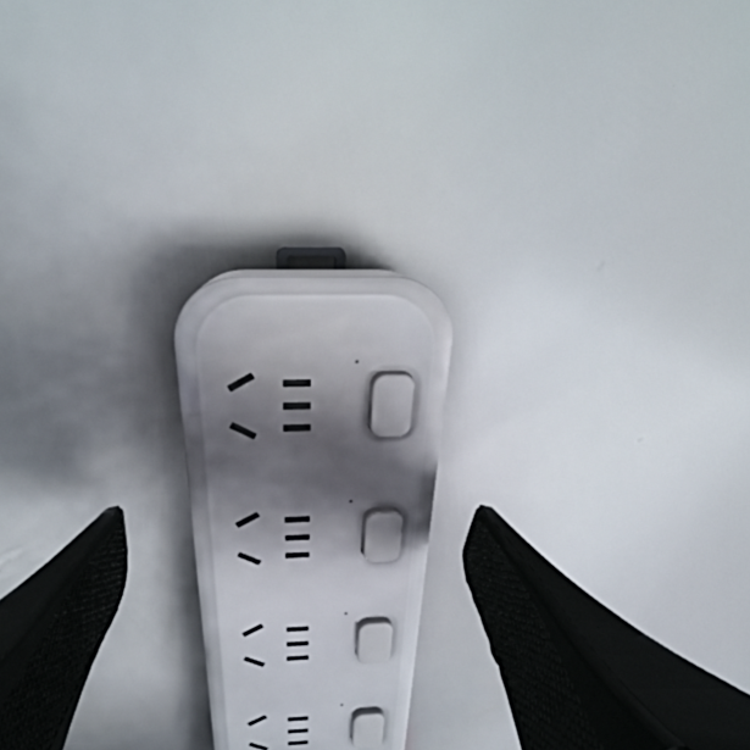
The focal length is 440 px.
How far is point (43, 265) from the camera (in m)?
0.126
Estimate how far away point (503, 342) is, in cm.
14.4
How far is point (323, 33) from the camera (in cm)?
11.3
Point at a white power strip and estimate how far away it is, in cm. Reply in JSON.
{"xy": [334, 396], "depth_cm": 11.7}
